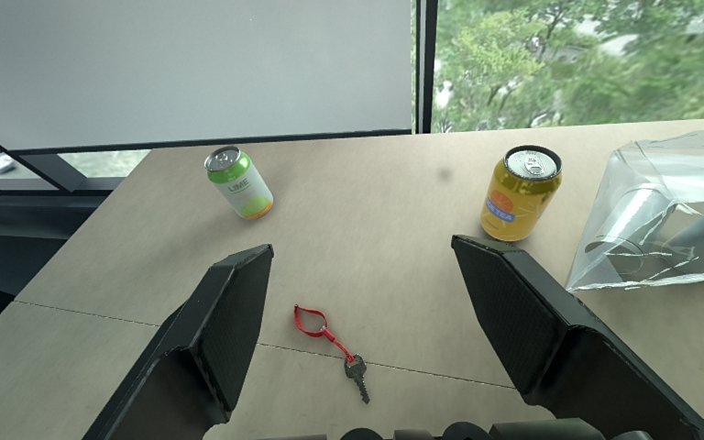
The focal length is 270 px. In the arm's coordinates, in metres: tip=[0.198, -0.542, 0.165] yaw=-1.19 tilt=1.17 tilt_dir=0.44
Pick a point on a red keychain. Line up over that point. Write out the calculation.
Red keychain: pixel (357, 368)
Going straight down, the gripper lands at: (395, 362)
Gap right in the image ~ -0.042 m
Gap up in the image ~ -0.004 m
Image right, in the arm's axes = (cos(yaw), sin(yaw)) = (cos(-1.19), sin(-1.19)) = (0.372, -0.928)
Image up, in the arm's axes = (-sin(yaw), cos(yaw)) = (0.928, 0.372)
Move = gap right * image right + gap up * image up = -0.042 * (0.372, -0.928) + (-0.004) * (0.928, 0.372) = (-0.019, 0.037) m
Target = tip + move = (0.198, -0.542) + (-0.019, 0.037) = (0.179, -0.505) m
Distance to move = sqrt((-0.019)**2 + 0.037**2) = 0.042 m
Lined up before moving (within 0.02 m)? 0.042 >= 0.02, so no
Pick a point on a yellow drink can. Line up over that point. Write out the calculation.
Yellow drink can: pixel (508, 197)
Going straight down, the gripper lands at: (395, 362)
Gap right in the image ~ 0.148 m
Gap up in the image ~ 0.136 m
Image right, in the arm's axes = (cos(yaw), sin(yaw)) = (cos(-1.19), sin(-1.19)) = (0.372, -0.928)
Image up, in the arm's axes = (-sin(yaw), cos(yaw)) = (0.928, 0.372)
Move = gap right * image right + gap up * image up = 0.148 * (0.372, -0.928) + 0.136 * (0.928, 0.372) = (0.181, -0.087) m
Target = tip + move = (0.198, -0.542) + (0.181, -0.087) = (0.379, -0.629) m
Distance to move = sqrt(0.181**2 + (-0.087)**2) = 0.201 m
Lined up before moving (within 0.02 m)? 0.201 >= 0.02, so no
